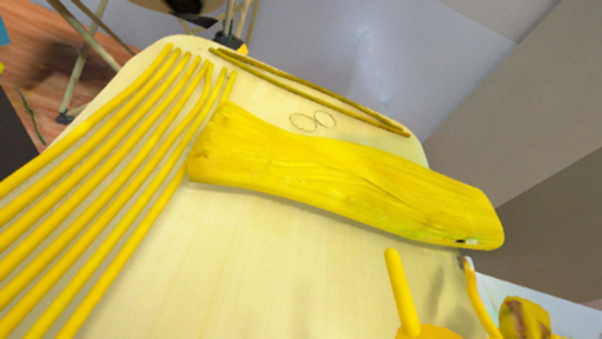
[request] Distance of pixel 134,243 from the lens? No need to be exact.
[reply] 15 centimetres.
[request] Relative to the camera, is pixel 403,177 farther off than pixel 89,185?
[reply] Yep.
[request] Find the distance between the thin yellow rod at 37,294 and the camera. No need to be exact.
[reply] 12 centimetres.
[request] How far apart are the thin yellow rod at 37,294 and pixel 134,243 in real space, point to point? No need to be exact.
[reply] 4 centimetres.
